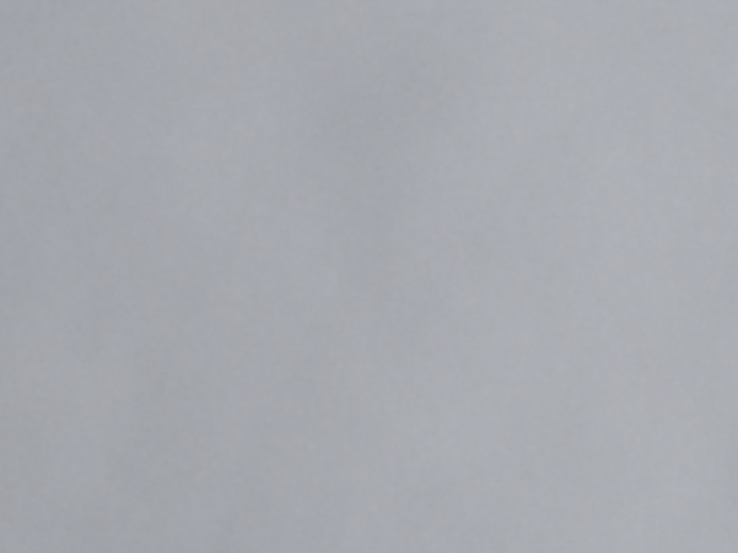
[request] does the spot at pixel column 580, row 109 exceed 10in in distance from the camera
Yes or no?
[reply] yes
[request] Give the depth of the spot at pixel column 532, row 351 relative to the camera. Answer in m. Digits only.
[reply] 0.409
